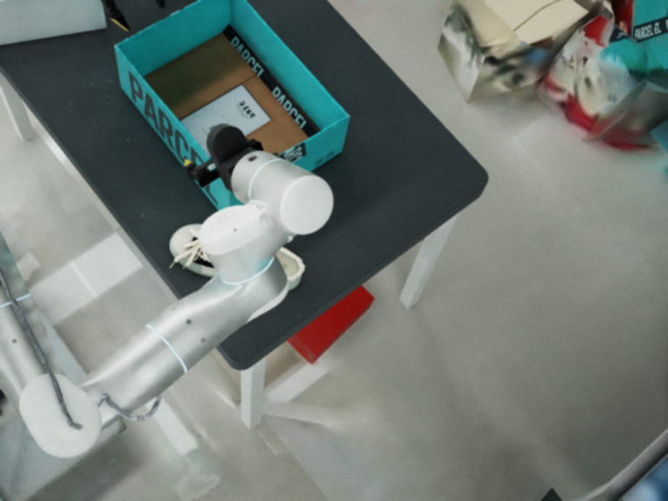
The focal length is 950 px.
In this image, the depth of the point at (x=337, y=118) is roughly 1.94 meters.
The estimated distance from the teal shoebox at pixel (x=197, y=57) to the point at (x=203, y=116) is 0.15 meters.
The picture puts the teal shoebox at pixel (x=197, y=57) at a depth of 2.10 meters.
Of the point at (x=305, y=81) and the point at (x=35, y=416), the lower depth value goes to the point at (x=35, y=416).
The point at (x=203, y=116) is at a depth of 2.04 meters.
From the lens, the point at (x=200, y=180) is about 1.70 meters away.
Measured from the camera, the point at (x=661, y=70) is 2.74 meters away.
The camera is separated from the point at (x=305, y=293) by 1.90 meters.
